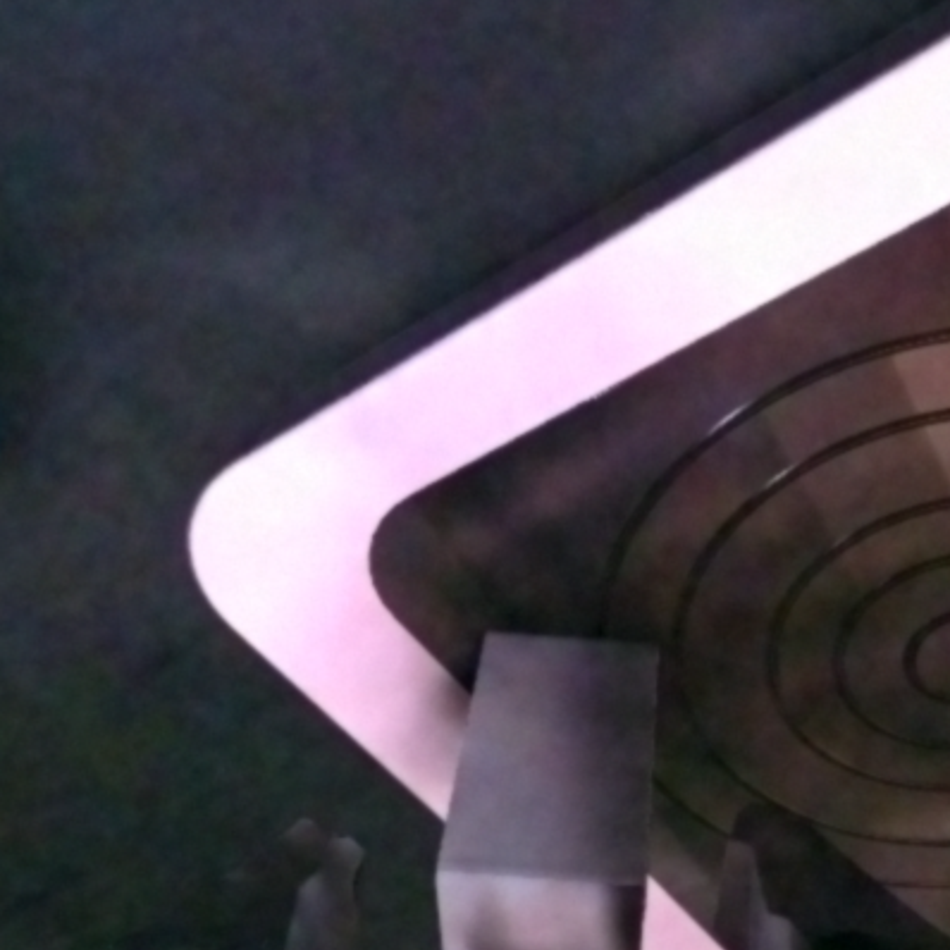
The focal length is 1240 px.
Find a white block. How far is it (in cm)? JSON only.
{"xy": [545, 779], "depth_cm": 13.7}
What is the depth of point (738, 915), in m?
0.137
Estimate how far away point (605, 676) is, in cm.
14.9
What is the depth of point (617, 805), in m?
0.134
